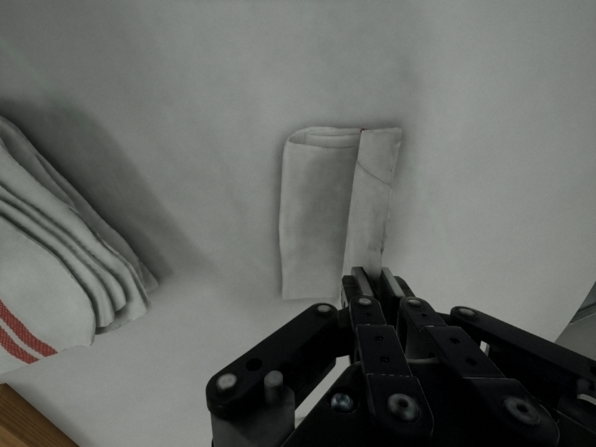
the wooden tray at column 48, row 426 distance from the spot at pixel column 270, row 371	0.340 m
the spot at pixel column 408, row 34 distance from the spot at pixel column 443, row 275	0.215 m
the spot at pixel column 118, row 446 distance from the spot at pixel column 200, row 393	0.122 m
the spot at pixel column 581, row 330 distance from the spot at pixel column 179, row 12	0.920 m
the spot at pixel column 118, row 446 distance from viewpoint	0.318 m
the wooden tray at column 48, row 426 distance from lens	0.275 m
